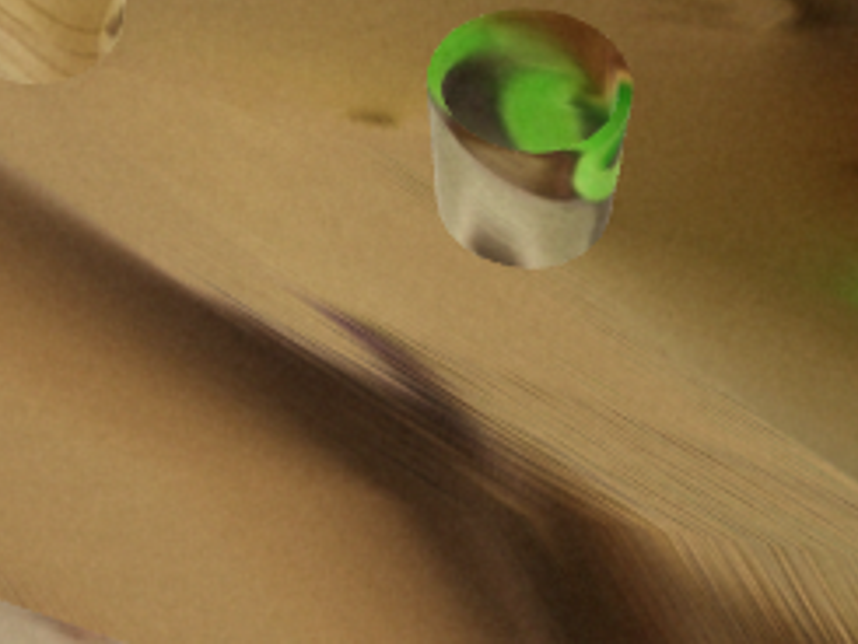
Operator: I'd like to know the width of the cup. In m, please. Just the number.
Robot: 0.08
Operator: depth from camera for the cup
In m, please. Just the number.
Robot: 2.98
